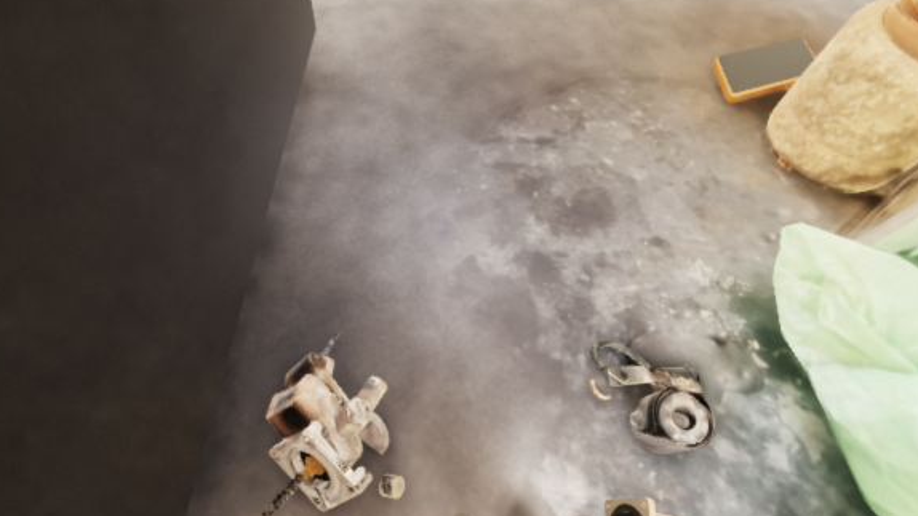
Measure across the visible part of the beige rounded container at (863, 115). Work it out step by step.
Real size ≈ 14.0 cm
Edge pixels: (821, 52), (902, 172)
Size in pixels = √((902 - 821)² + (172 - 52)²) = 145 px
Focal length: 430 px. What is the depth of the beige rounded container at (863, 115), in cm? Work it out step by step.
Distance = focal length × real size / size in pixels = 430 × 14.0 / 145 = 41.5 cm
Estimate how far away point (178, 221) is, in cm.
21.2
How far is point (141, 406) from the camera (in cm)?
19.2
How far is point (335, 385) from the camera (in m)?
0.27
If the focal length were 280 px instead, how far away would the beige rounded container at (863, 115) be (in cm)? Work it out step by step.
Distance = focal length × real size / size in pixels = 280 × 14.0 / 145 = 27.0 cm
